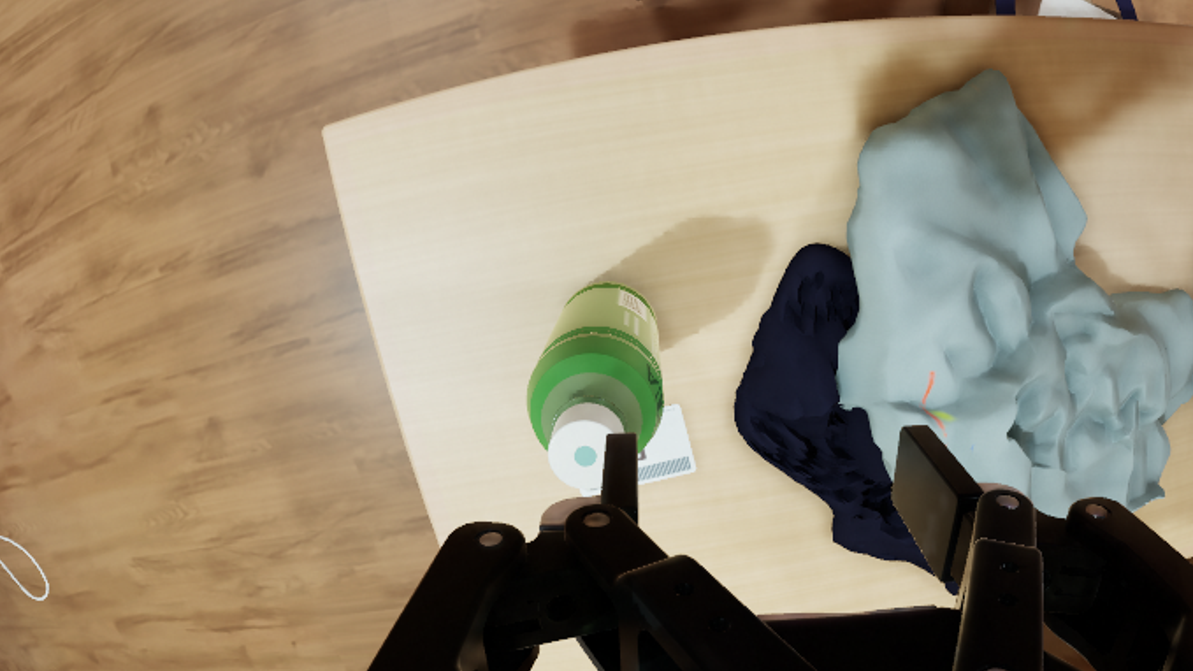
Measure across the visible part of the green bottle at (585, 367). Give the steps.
Physical size ≈ 6.0 cm
Endpoints: (534, 367), (660, 367)
Apparent size = 660 − 534 = 126 px
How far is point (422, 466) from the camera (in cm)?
50.8
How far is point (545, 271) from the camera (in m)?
0.457
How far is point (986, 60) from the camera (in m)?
0.402
